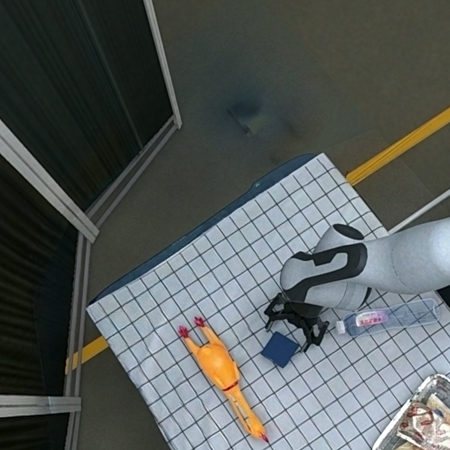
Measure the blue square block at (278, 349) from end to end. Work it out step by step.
Physical span: about 6.9 cm
Edges: (271, 361), (287, 337)
Apparent span = sqrt((287 - 271)^2 + (361 - 337)^2) = 29 px
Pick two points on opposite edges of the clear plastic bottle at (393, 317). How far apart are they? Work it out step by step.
Physical span: about 21.9 cm
Edges: (344, 326), (438, 309)
Apparent span = sqrt((438 - 344)^2 + (326 - 309)^2) = 96 px
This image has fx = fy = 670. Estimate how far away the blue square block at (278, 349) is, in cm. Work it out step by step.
Depth = focal length * physical span / apparent span = 670 * 6.9 / 29 = 159.4 cm
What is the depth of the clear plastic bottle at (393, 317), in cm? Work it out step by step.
Depth = focal length * physical span / apparent span = 670 * 21.9 / 96 = 152.8 cm
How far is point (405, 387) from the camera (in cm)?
156.0
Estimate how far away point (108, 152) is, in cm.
207.6
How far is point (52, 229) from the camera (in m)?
1.95
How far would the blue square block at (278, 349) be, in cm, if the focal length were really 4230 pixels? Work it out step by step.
Depth = focal length * physical span / apparent span = 4230 * 6.9 / 29 = 1006.4 cm
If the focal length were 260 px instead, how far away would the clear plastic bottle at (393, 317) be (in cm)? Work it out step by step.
Depth = focal length * physical span / apparent span = 260 * 21.9 / 96 = 59.3 cm
